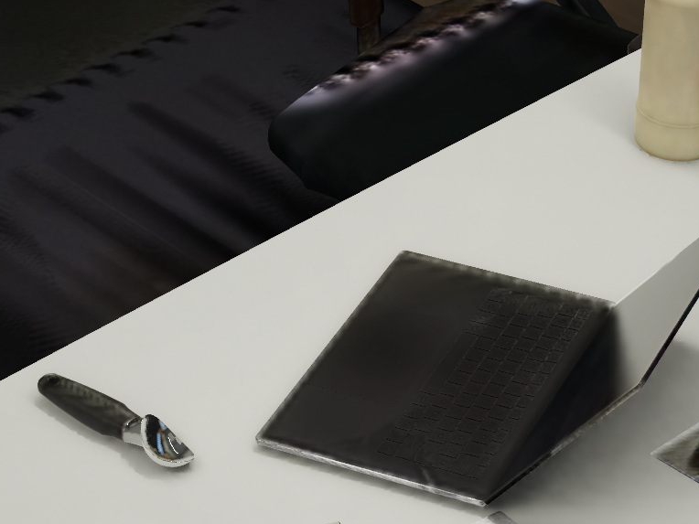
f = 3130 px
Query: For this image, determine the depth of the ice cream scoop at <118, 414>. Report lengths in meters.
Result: I'd estimate 2.9 meters.
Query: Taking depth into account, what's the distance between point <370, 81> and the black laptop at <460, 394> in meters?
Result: I get 1.1 meters.
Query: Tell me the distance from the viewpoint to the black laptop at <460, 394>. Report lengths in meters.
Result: Roughly 2.9 meters from the viewpoint.
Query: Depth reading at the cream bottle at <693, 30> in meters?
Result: Approximately 3.2 meters.
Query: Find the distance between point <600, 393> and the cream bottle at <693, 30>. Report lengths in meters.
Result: Approximately 0.6 meters.
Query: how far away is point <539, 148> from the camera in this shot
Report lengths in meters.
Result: Roughly 3.3 meters from the viewpoint.
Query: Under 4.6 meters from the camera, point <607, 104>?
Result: Yes.
